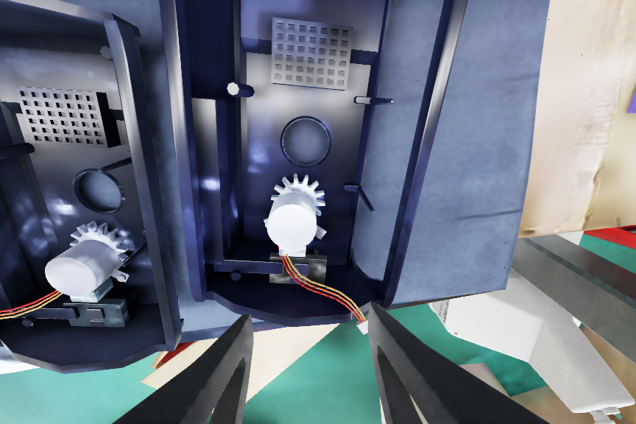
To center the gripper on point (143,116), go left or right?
It's left for point (143,116).
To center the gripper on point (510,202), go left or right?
It's right for point (510,202).
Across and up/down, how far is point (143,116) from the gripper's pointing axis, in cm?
Shift 7.5 cm to the left and 7.5 cm up.
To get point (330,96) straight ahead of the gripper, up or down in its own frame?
In gripper coordinates, the vertical direction toward point (330,96) is up.
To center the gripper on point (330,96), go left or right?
It's right for point (330,96).
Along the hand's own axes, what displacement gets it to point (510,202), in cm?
The TCP reaches point (510,202) after a tool-frame translation of 15.3 cm to the right, 1.0 cm up and 10.4 cm forward.
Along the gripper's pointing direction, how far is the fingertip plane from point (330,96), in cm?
Approximately 9.2 cm.
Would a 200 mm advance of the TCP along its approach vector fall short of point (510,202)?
nope
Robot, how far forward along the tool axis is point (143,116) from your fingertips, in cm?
Estimated 5.0 cm.
